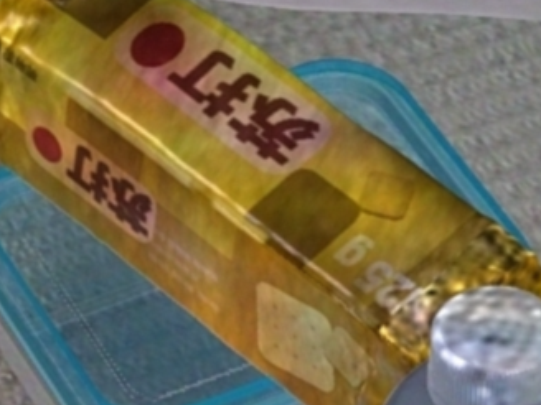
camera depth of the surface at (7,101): 104.5 centimetres
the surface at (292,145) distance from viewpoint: 101.0 centimetres
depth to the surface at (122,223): 103.0 centimetres
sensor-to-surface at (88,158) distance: 102.9 centimetres
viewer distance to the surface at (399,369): 96.7 centimetres
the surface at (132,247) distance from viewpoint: 103.2 centimetres
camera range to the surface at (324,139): 101.2 centimetres
